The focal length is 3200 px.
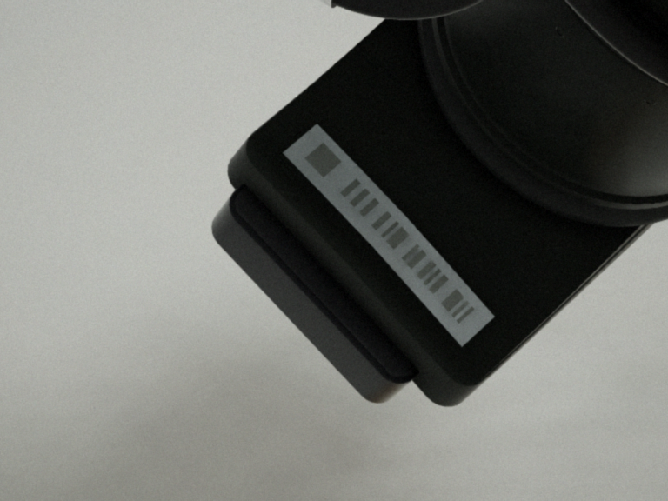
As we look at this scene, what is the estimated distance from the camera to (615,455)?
2.021ft

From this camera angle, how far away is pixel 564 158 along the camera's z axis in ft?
1.51

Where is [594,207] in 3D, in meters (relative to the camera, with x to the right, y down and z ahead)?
(0.038, -0.006, 0.471)

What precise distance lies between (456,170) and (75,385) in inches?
7.30

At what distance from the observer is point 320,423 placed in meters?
0.63

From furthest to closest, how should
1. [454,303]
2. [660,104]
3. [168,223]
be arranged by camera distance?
[168,223], [454,303], [660,104]

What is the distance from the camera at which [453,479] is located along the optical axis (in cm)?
61.6

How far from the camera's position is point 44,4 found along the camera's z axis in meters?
0.71

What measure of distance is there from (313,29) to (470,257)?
0.764 feet

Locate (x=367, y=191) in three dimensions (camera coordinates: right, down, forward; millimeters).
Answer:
(5, -9, 469)

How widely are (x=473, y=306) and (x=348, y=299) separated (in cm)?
1.9

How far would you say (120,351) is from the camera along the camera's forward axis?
0.65 metres

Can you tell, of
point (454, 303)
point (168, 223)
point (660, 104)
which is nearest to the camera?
point (660, 104)

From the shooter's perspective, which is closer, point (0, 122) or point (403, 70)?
point (403, 70)

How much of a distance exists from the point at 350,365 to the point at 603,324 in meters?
0.17

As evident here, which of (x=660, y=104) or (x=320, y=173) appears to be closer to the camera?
(x=660, y=104)

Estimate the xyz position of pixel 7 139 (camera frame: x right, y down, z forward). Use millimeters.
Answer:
(-70, -24, 685)

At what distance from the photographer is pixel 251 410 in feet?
2.07

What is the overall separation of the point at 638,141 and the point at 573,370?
0.19 meters

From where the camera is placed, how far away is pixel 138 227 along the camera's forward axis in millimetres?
666

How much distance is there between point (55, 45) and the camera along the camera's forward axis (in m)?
0.70

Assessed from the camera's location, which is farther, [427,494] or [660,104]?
[427,494]
